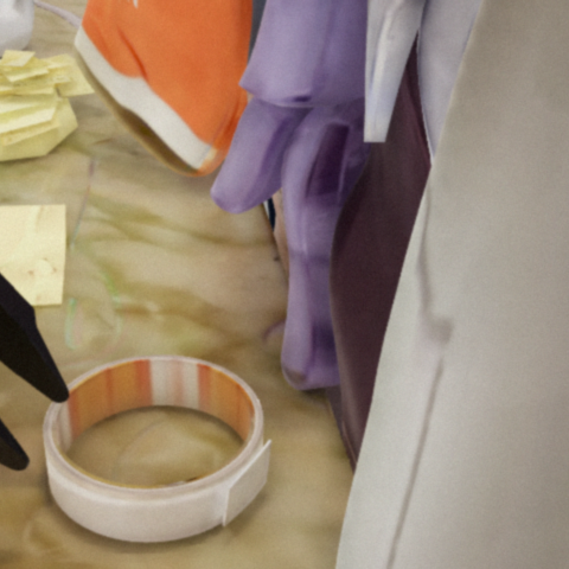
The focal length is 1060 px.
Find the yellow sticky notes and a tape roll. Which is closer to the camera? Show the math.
Yellow sticky notes: at (11, 138), depth: about 65.2 cm
Tape roll: at (186, 375), depth: about 45.7 cm
Comparison: 45.7 < 65.2
Closer: tape roll
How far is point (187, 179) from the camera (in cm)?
65.1
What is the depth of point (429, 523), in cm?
23.1
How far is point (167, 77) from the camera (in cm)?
61.1
